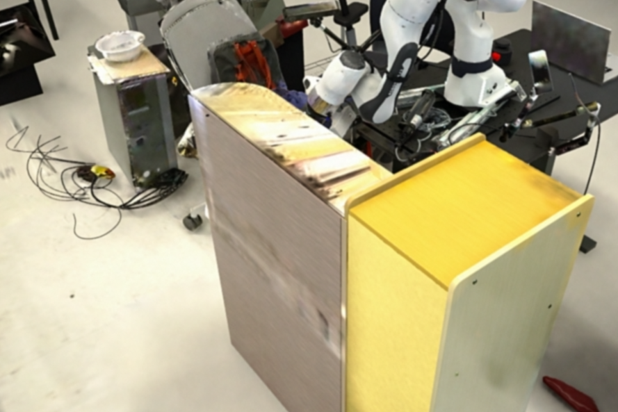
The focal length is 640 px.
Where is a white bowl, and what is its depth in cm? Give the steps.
Location: (125, 43)
Edge pixels: (96, 49), (143, 42)
Size in pixels = √((143 - 96)² + (49 - 42)²) = 48 px
True size ≈ 19.5 cm
Depth = focal length × true size / size in pixels = 640 × 19.5 / 48 = 260.0 cm
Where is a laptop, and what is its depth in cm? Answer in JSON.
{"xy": [564, 41], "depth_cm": 220.2}
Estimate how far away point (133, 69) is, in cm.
269.0
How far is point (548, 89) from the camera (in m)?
1.464
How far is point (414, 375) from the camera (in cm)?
127.9
